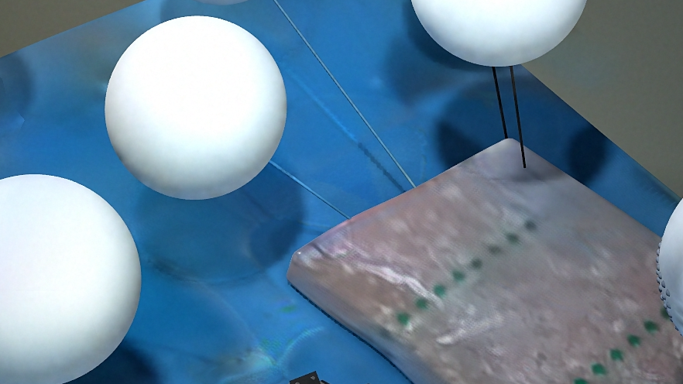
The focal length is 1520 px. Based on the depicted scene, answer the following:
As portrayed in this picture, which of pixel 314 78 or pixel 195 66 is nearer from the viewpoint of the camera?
pixel 195 66

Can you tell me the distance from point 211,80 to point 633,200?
0.627m

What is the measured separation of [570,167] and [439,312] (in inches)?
13.68

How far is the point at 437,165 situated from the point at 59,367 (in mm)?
711

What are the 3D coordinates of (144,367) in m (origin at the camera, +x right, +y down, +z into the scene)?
(-0.223, 0.198, 1.718)

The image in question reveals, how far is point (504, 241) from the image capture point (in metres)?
1.784

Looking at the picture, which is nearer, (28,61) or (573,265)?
(573,265)

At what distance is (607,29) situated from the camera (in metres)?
3.193

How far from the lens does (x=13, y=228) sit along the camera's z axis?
1.351 metres

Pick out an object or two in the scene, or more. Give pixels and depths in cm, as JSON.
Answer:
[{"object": "white ball", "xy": [49, 330], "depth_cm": 135.0}]

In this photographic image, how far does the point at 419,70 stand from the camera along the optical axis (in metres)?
2.072

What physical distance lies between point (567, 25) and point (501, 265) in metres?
0.319

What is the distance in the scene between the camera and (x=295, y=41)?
2.105 metres

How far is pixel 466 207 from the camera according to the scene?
1822 mm

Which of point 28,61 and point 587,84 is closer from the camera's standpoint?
point 28,61

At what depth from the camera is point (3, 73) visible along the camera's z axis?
2.038 m

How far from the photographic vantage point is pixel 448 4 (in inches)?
60.99

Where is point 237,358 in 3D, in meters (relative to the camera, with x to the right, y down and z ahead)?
(-0.119, 0.190, 1.730)
